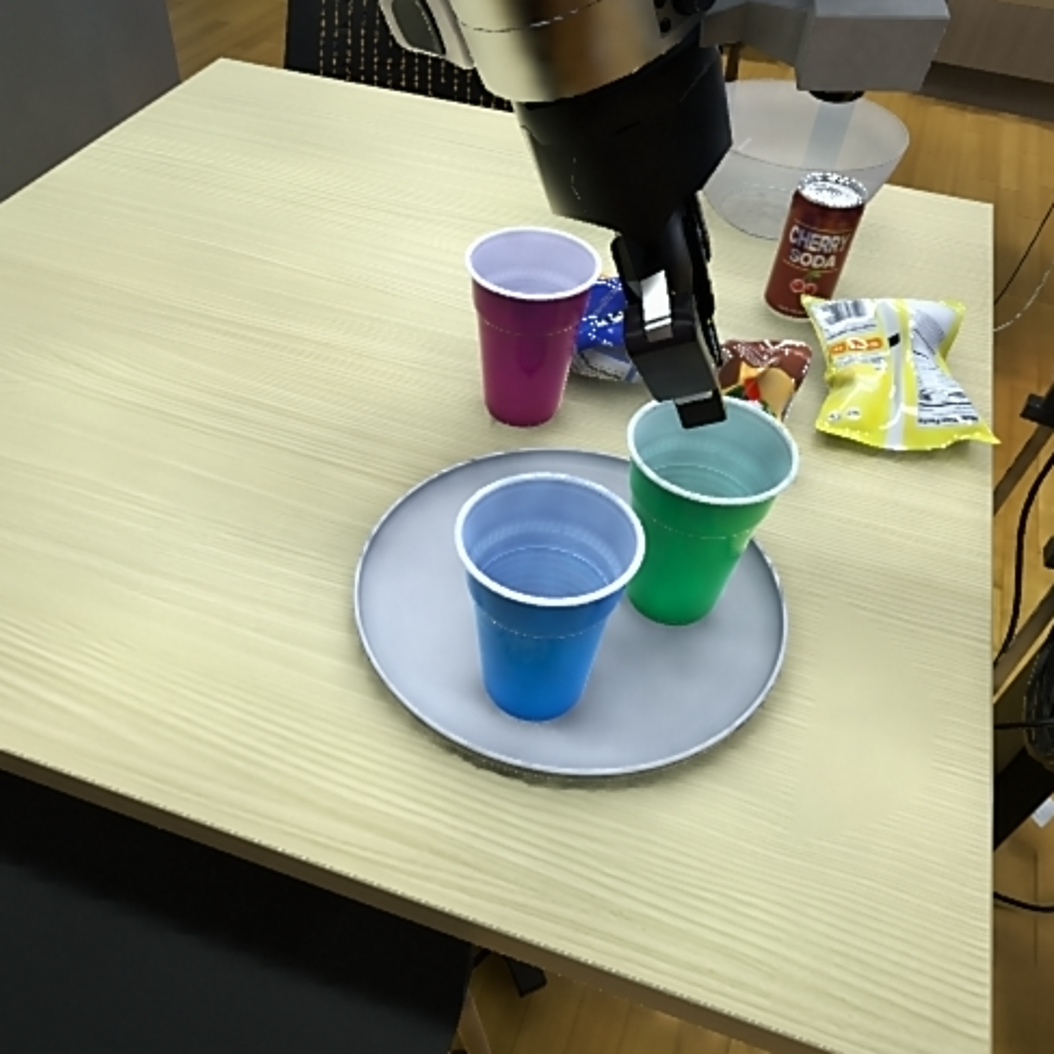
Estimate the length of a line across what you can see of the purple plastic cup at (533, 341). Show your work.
True size ~ 13.7 cm
Endpoints: (533, 227), (533, 425)
Size in the image = 425 - 227 = 198 px
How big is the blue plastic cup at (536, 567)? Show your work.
True size ~ 12.6 cm
Endpoints: (484, 686), (577, 477)
Size in the image = sqrt((577 - 484)**2 + (686 - 477)**2) = 229 px
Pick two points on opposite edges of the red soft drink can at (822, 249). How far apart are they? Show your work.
True size ~ 5.5 cm
Endpoints: (781, 236), (846, 258)
Size in the image = sqrt((846 - 781)**2 + (258 - 236)**2) = 69 px
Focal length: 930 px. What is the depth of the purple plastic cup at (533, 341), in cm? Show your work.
Depth = focal length * true size / size in the image = 930 * 13.7 / 198 = 64.3 cm
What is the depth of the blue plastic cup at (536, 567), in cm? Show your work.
Depth = focal length * true size / size in the image = 930 * 12.6 / 229 = 51.2 cm
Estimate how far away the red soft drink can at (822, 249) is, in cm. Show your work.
Depth = focal length * true size / size in the image = 930 * 5.5 / 69 = 74.1 cm
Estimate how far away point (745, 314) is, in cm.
80.7
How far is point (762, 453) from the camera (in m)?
0.526
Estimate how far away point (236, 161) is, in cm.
95.6
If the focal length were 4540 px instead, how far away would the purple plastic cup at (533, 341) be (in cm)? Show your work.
Depth = focal length * true size / size in the image = 4540 * 13.7 / 198 = 314.1 cm
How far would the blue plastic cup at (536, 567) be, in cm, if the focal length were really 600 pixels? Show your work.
Depth = focal length * true size / size in the image = 600 * 12.6 / 229 = 33.0 cm
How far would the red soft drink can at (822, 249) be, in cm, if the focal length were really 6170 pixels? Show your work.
Depth = focal length * true size / size in the image = 6170 * 5.5 / 69 = 491.8 cm
